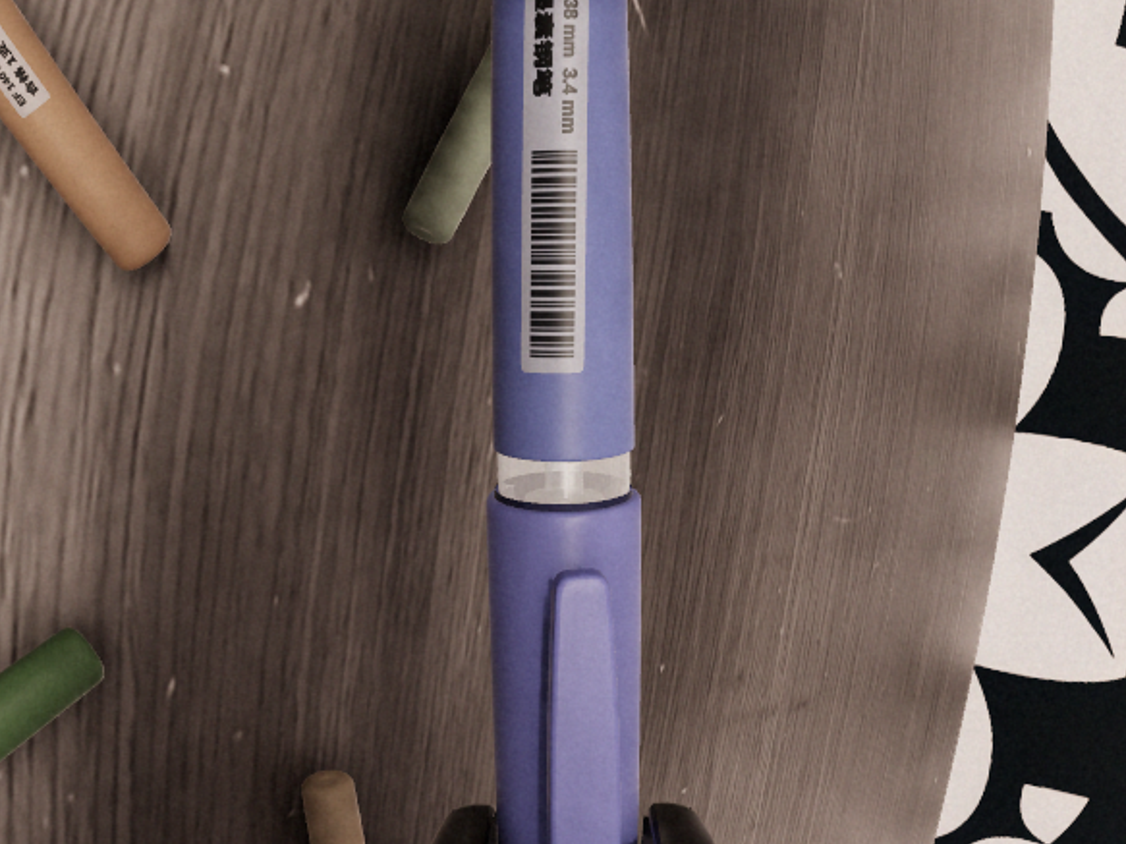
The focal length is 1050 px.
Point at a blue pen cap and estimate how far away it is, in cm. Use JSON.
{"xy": [537, 572], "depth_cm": 8.3}
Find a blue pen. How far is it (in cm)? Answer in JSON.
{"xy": [582, 450], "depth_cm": 8.3}
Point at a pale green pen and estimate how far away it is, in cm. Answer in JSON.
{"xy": [427, 221], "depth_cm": 18.2}
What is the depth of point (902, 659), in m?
0.40
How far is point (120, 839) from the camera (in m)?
0.16
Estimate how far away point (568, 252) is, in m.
0.08
